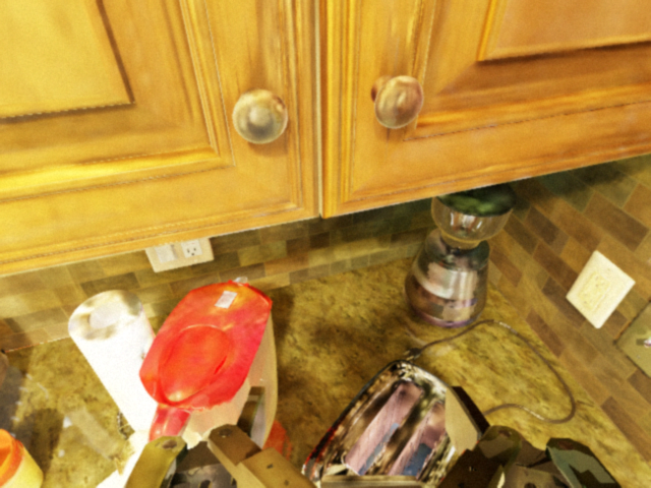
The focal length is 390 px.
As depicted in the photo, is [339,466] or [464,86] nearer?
[464,86]

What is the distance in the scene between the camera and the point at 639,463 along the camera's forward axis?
2.092 ft

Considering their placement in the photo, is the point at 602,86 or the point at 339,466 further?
the point at 339,466

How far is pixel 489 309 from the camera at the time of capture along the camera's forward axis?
0.871 m

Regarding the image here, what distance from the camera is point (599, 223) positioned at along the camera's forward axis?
2.065 ft

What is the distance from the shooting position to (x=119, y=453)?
25.53 inches

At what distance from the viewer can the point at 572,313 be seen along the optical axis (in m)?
0.720

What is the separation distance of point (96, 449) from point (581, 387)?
0.864 meters

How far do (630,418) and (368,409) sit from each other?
470 mm

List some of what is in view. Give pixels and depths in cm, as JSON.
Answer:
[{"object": "kitchen appliance", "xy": [454, 302], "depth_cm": 79.0}, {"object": "orange cup", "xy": [11, 470], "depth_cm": 54.4}]

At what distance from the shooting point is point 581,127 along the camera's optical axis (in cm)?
30.9

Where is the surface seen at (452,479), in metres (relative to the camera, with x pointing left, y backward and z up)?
(-0.037, -0.114, -0.068)

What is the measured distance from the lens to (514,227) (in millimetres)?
819

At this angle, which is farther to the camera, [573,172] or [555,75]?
[573,172]

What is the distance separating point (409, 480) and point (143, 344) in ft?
1.611

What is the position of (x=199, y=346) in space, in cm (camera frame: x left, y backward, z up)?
(15.9, -50.0, -13.0)

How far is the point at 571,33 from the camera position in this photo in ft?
0.825

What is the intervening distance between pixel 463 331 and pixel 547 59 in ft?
2.129
